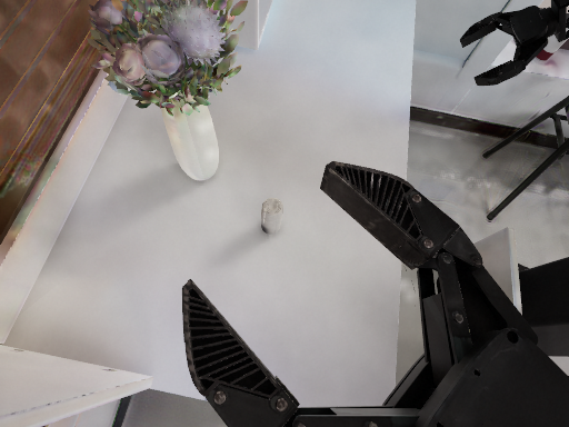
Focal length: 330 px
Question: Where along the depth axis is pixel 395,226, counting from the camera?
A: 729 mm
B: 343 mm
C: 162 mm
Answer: C

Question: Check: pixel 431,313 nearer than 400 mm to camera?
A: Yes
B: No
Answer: A

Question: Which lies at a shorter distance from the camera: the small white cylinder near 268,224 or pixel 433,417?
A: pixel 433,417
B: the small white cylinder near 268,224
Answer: A

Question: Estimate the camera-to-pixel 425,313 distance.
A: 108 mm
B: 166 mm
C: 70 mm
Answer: B

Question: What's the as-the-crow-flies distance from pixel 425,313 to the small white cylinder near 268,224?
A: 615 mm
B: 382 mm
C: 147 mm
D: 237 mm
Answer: B

